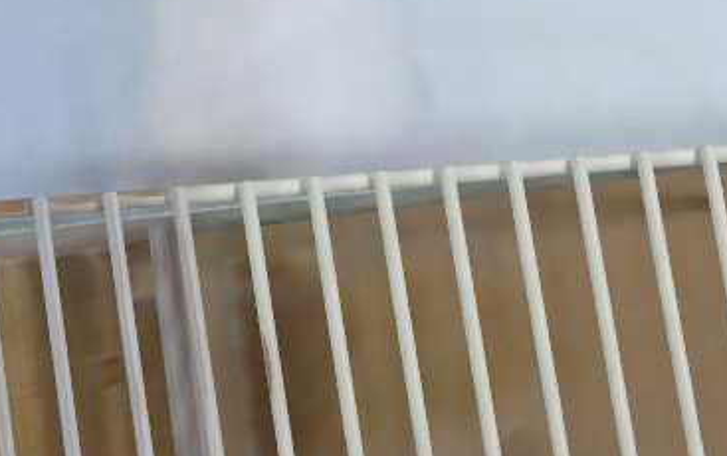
Q1. How far away does the surface at (298, 48) sit from the point where this was shot? Measure in millimeters.
A1. 1052

Q2. How far away from the viewer does the surface at (236, 290) sit? Measure in millimeters.
A2. 1050

Q3. is the surface at (222, 240) closer than 600 mm to the camera
A3. no

Q4. What distance separates the surface at (236, 290) from the surface at (375, 98)? Measure in millimeters.
A4. 63

Q5. What's the camera's distance to the surface at (375, 98)? Measure in millimeters.
A5. 1049

